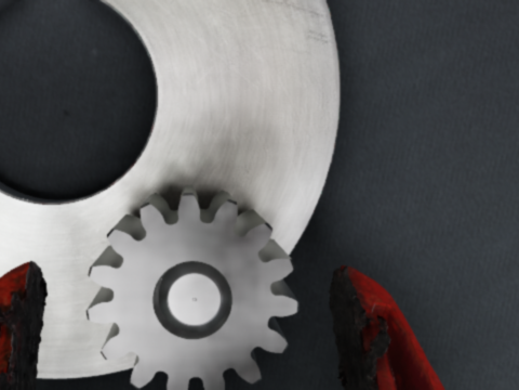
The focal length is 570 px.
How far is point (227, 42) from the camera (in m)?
0.133
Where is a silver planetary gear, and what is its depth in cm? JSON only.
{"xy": [215, 349], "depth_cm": 11.3}
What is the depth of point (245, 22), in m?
0.132
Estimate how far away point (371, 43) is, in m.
0.141
